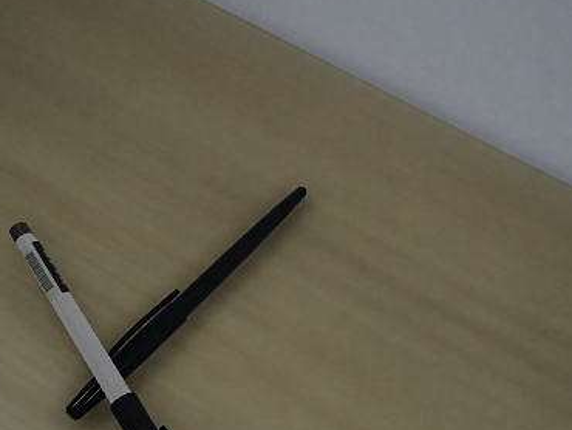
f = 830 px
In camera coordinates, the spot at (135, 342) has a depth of 31.1 cm.
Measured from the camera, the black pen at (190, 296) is 33.0 cm away.
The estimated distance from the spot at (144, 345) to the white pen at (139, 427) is 3.7 cm.
